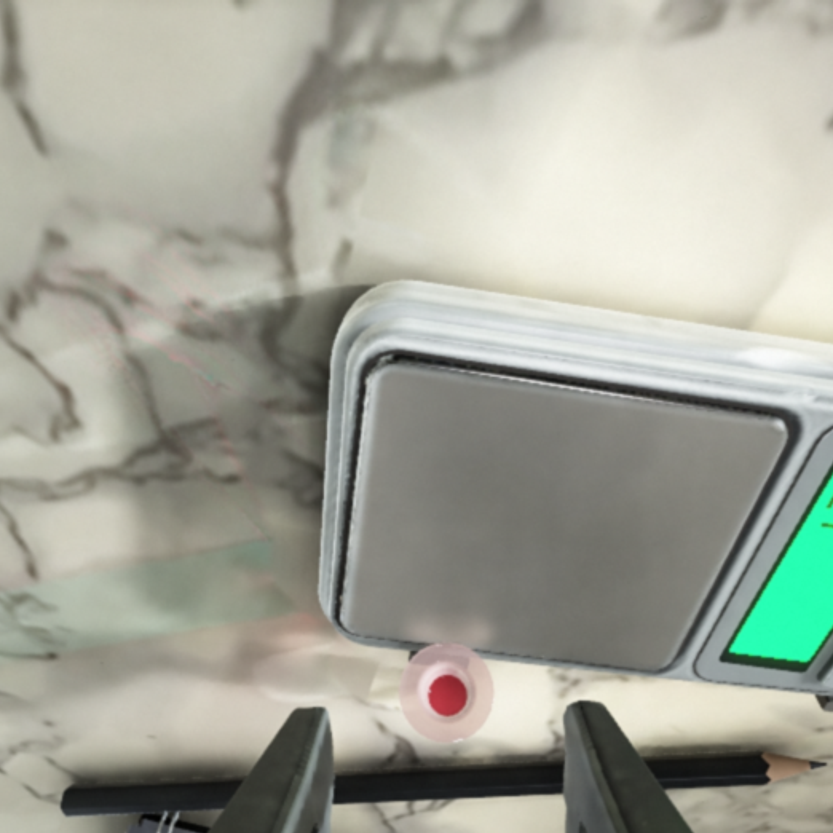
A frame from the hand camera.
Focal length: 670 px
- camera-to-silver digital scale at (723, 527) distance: 9.7 cm.
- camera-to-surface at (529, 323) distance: 8.6 cm.
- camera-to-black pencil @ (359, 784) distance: 15.3 cm.
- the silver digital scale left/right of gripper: Right.
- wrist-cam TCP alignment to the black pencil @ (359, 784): 1.9 cm left, 5.7 cm down.
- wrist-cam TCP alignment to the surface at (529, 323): 1.0 cm right, 5.6 cm up.
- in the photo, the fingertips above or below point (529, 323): Below.
